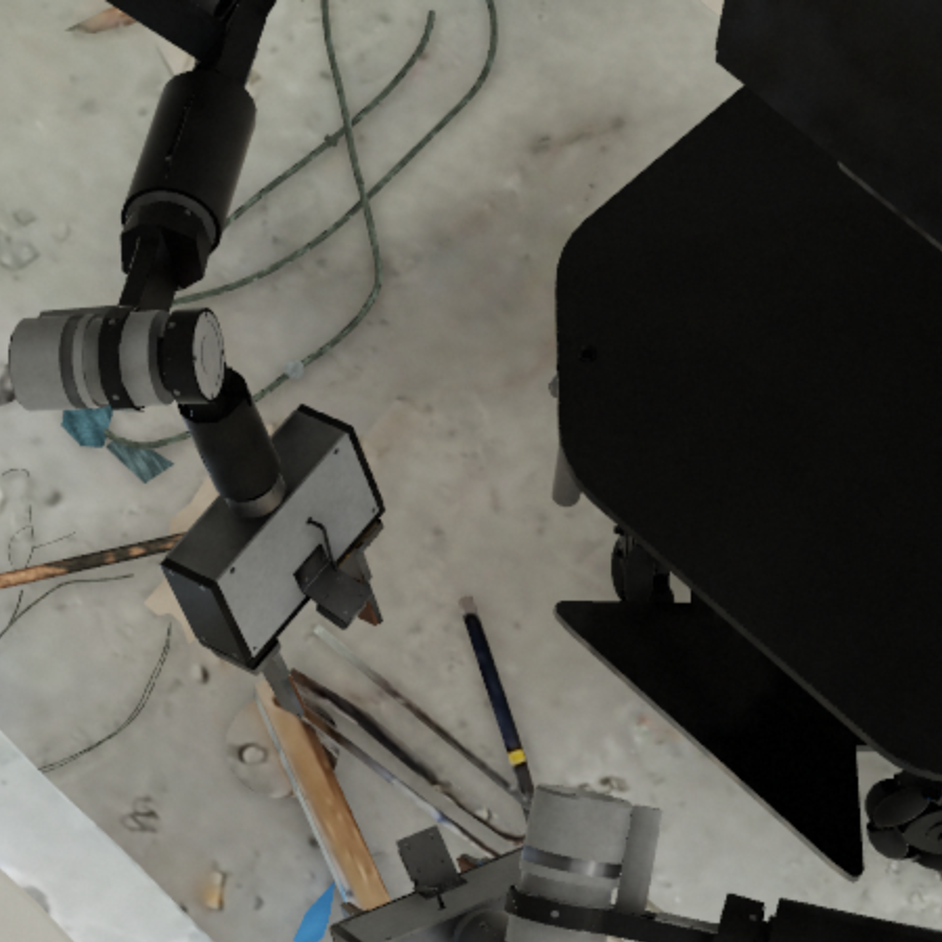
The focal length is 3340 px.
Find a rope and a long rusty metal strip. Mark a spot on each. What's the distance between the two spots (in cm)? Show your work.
Rope: at (130, 451), depth ≈ 243.1 cm
Long rusty metal strip: at (107, 557), depth ≈ 236.6 cm
Gap across the image ≈ 7.9 cm
Depth gap = 243.1 − 236.6 = 6.5 cm
Distance = √(gap across the image² + depth gap²) = √(7.9² + 6.5²) = 10.2 cm
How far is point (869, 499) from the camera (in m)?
2.074
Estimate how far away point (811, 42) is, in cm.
176.2
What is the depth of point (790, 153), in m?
2.187
